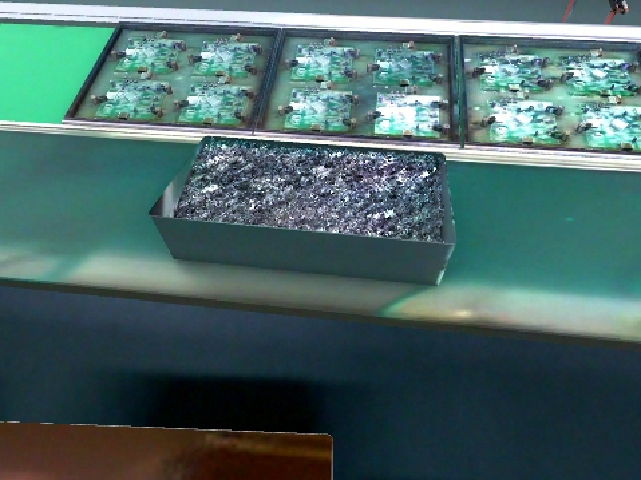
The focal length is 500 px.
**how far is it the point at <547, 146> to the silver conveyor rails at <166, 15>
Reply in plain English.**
~736 millimeters

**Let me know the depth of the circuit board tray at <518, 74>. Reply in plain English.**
I'd say 851 millimeters.

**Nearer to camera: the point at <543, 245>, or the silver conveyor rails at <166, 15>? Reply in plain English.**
Pretty sure it's the point at <543, 245>.

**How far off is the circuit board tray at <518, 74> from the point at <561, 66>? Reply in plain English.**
Roughly 79 millimeters in a straight line.

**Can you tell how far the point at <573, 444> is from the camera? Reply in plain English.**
About 1216 millimeters from the camera.

